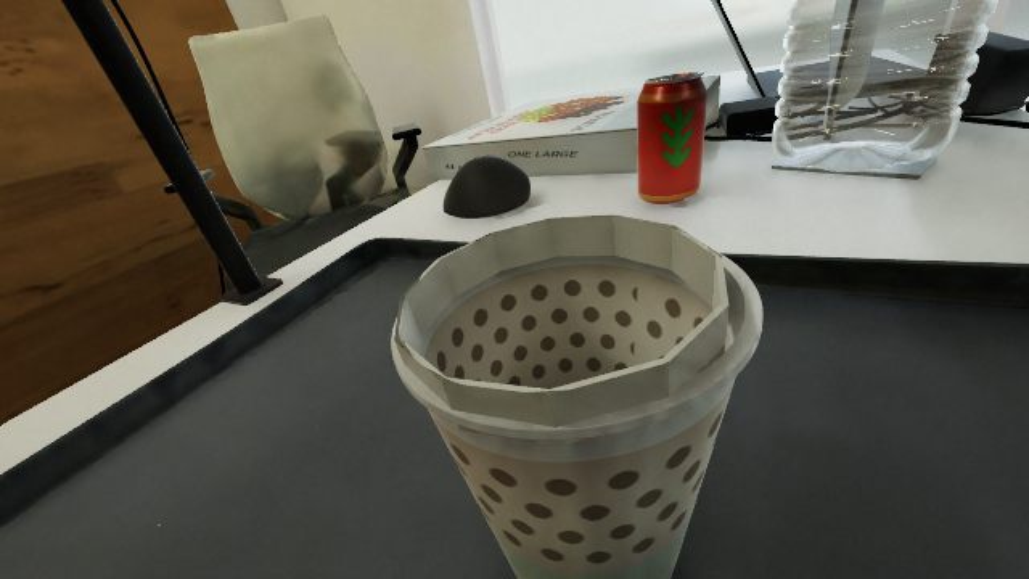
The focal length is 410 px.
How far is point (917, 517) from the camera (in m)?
0.14
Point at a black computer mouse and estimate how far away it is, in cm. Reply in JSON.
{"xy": [468, 193], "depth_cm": 50.3}
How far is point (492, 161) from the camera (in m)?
0.51
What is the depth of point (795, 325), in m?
0.24
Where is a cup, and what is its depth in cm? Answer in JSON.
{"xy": [539, 367], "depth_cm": 15.7}
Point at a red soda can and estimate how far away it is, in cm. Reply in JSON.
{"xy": [674, 174], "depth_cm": 41.6}
